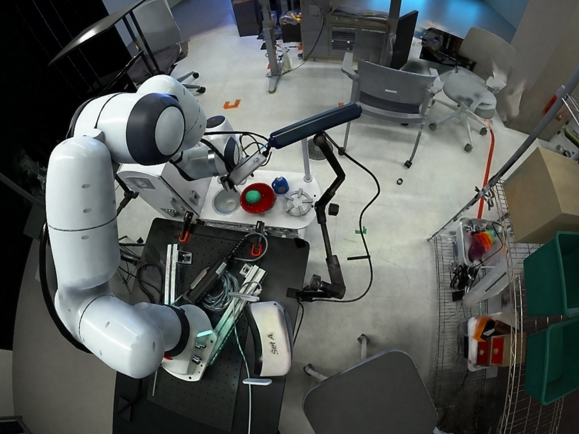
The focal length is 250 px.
Q1. Next: the desk chair near 356,412 or the red bowl near 261,205, which is closer to the camera?
A1. the desk chair

Q2. From where this photo was taken, how far away is the white headset near 271,342 in centimeters?
A2. ~54.4 centimeters

Q3. Camera-to-point 174,213 range in centimeters?
A3. ~125.1 centimeters

Q4. Which would the camera see as farther away: point 87,251 or point 359,279?
A4. point 359,279

Q5. Depth-wise, which is further back, point 324,380 or point 205,292?
A5. point 324,380

Q6. What's the distance from my viewpoint to point 335,243 in centimeters?
A6. ~152.5 centimeters

Q7. Depth to point 118,412, please. (Unit: centimeters)
A7. ~55.0 centimeters

Q8. I'd like to know the distance between the desk chair near 356,412 and the white headset near 271,342. (Unit: centimeters)
A8. ~53.4 centimeters

